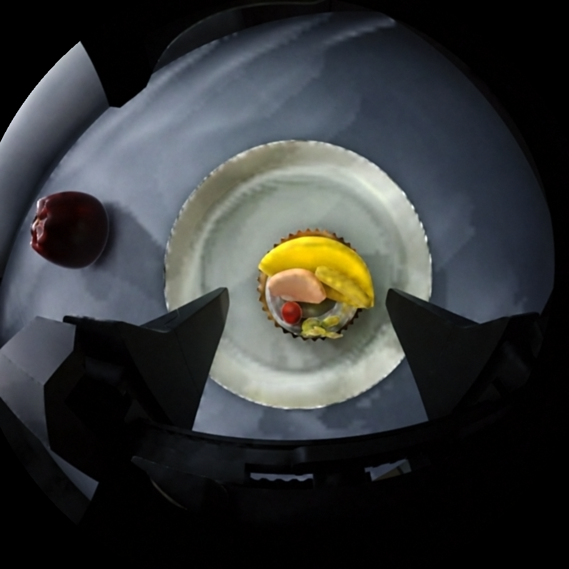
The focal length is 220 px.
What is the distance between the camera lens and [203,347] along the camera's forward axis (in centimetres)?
8.2

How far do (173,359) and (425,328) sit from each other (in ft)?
0.317

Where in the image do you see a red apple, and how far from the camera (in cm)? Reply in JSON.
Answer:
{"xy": [70, 243], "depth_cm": 11.5}

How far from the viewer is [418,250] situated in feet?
0.477

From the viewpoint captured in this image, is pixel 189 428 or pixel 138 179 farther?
pixel 138 179

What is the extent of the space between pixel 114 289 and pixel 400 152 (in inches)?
12.03

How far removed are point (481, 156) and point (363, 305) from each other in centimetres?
27.4

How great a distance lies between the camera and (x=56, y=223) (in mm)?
98

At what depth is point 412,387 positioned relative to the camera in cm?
16.9

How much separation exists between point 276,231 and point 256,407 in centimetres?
14.9

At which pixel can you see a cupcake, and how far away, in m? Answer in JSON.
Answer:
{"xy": [330, 282], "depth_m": 0.097}

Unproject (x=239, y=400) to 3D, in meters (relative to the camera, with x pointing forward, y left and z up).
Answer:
(0.171, 0.039, -0.102)

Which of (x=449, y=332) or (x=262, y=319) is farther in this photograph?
(x=262, y=319)

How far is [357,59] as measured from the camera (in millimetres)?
157

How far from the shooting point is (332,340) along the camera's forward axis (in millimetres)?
165

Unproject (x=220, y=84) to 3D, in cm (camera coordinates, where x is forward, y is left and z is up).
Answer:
(16.1, 7.0, 21.8)

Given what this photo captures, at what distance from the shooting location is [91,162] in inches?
6.52

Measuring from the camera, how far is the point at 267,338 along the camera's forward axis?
16.5 centimetres
